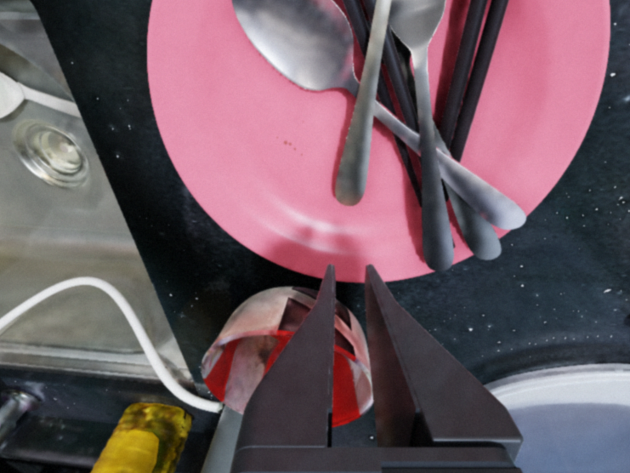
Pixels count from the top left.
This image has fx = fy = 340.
Q: Can you tell how far the black chopstick at (x=471, y=38) is from the camera? Use a full sentence.
A: The estimated depth of the black chopstick at (x=471, y=38) from the camera is 14.8 centimetres.
Q: What's nearer the camera in this picture, the metal utensil at (x=414, y=14) or the metal spoon at (x=349, y=194)? Use a full sentence.
A: Of the metal spoon at (x=349, y=194) and the metal utensil at (x=414, y=14), the one nearer the lens is the metal utensil.
Q: Estimate how far from the lens pixel (x=377, y=280) is. Use a full sentence.
A: The camera sees pixel (x=377, y=280) at a depth of 13.2 centimetres.
